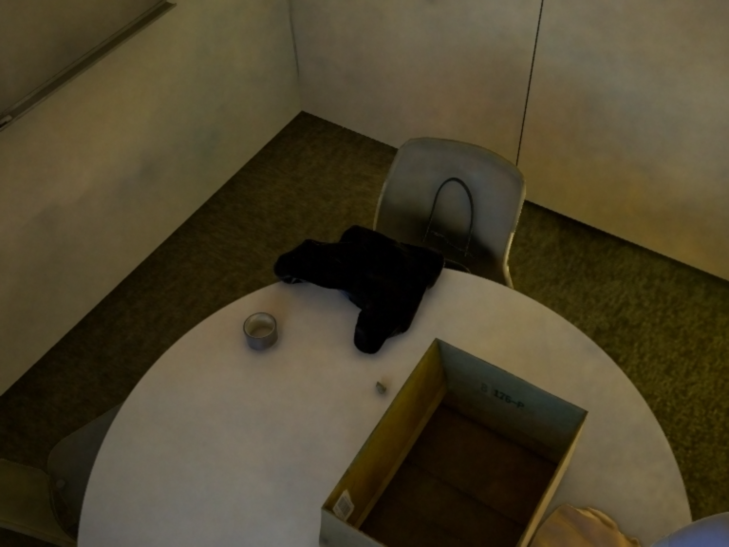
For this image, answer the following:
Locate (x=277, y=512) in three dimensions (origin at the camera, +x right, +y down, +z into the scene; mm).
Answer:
(-196, 540, 1682)

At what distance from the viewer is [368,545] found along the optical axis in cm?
139.7

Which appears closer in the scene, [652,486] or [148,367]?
[652,486]

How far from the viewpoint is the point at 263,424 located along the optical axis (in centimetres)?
183.1

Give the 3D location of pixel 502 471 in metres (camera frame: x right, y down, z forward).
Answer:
(0.319, 0.457, 1.717)

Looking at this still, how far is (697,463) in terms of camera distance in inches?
98.35

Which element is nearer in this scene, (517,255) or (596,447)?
(596,447)

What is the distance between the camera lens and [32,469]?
198.1 centimetres

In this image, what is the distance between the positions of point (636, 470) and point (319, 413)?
0.759 metres

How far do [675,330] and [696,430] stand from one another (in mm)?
436

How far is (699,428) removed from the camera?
101.72 inches

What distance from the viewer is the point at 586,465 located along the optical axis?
1732 millimetres

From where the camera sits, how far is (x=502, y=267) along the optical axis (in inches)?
88.52

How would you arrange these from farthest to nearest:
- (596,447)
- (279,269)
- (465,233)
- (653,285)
1. (653,285)
2. (465,233)
3. (279,269)
4. (596,447)

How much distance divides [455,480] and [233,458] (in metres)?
0.527

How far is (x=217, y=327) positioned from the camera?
2.035 m

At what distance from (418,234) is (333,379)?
2.238 ft
